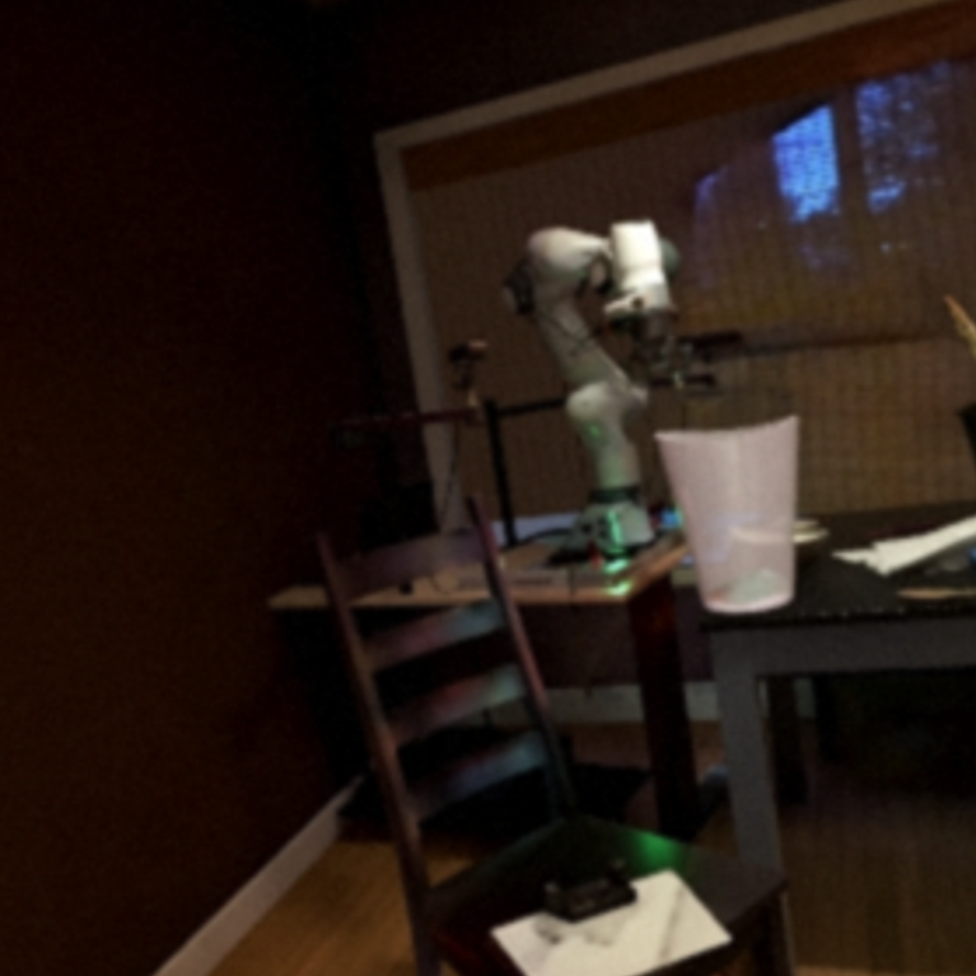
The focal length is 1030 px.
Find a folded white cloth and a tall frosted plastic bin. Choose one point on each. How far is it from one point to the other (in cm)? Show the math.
Folded white cloth: at (893, 564), depth ≈ 188.9 cm
Tall frosted plastic bin: at (750, 571), depth ≈ 182.3 cm
Difference across the image ≈ 28.6 cm
Depth difference = 188.9 − 182.3 = 6.6 cm
Straight-line distance = √(difference across the image² + depth difference²) = √(28.6² + 6.6²) = 29.4 cm
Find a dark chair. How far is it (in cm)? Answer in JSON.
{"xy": [515, 879], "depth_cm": 165.1}
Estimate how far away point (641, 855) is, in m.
1.661
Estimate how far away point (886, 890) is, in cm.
224.7
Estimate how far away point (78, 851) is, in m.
2.047
